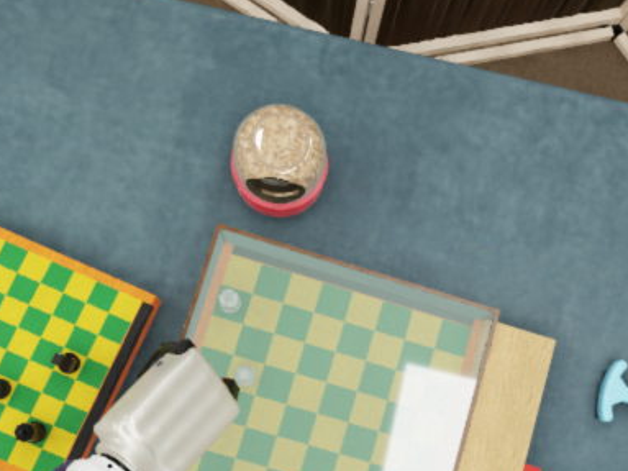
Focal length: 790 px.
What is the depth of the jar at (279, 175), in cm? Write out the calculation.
Physical size ~ 12.7 cm
Edges: (279, 103), (279, 216)
Size in the image = 216 - 103 = 113 px
Distance from the camera = focal length * physical size / size in the image = 790 * 12.7 / 113 = 88.8 cm
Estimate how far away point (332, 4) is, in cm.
148.1
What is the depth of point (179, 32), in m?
0.935
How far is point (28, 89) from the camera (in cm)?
90.7
